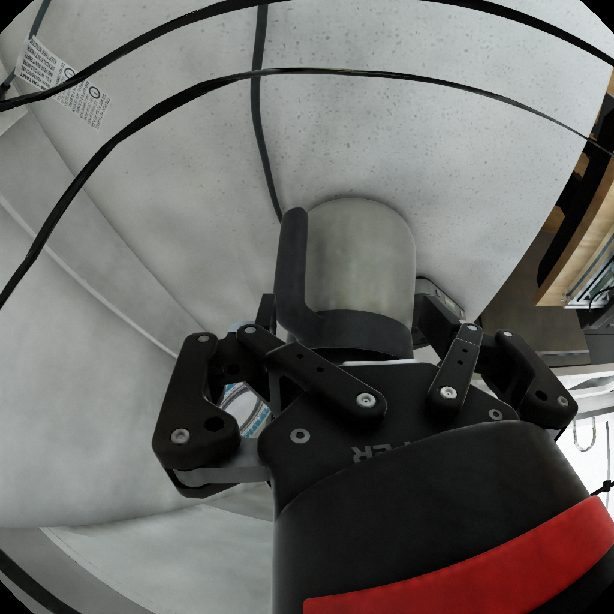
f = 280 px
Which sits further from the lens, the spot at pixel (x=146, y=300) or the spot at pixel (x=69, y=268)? the spot at pixel (x=146, y=300)
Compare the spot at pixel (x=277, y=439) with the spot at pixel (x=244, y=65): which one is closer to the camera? the spot at pixel (x=277, y=439)
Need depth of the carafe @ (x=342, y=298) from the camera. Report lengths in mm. 243 millimetres
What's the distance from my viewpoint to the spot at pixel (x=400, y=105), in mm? 194 millimetres
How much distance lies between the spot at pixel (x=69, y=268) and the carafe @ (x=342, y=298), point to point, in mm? 372 millimetres
